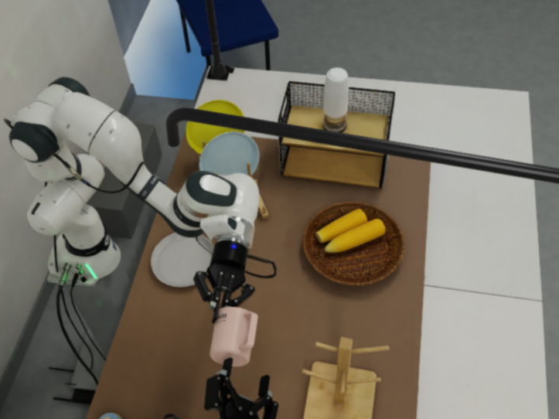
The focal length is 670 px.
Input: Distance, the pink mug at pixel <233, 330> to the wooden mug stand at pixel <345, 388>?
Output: Approx. 40 cm.
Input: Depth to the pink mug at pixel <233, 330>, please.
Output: Approx. 131 cm.
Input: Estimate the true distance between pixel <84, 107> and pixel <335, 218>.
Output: Approx. 85 cm.
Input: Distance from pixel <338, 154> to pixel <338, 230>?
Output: Approx. 32 cm.
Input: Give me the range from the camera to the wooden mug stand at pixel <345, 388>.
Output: Approx. 157 cm.
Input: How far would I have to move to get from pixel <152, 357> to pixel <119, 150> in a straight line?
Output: Approx. 62 cm.
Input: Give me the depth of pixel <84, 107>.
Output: Approx. 141 cm.
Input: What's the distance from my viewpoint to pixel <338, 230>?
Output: Approx. 192 cm.
